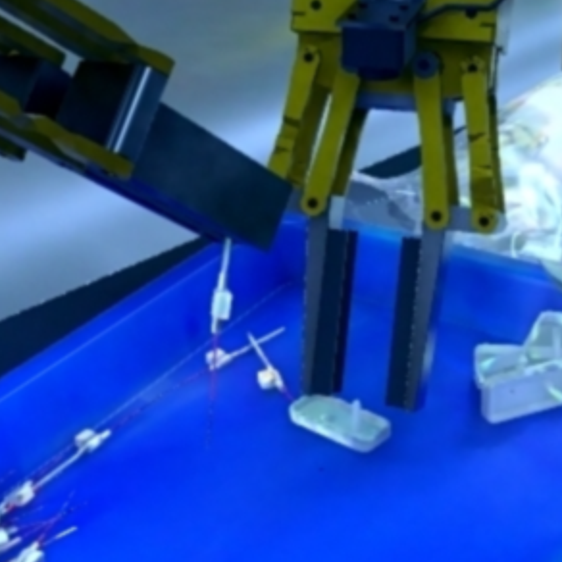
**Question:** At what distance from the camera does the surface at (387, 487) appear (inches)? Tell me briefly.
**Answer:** About 21.4 inches.

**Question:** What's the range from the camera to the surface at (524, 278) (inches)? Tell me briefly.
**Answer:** Around 25.0 inches.

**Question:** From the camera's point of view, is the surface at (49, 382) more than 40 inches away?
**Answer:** no

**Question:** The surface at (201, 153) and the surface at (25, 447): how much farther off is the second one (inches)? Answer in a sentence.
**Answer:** That's about 7.4 inches.

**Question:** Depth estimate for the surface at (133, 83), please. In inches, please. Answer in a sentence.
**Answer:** I'd estimate 12.9 inches.

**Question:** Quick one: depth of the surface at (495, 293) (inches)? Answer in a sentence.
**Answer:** It's about 25.3 inches away.

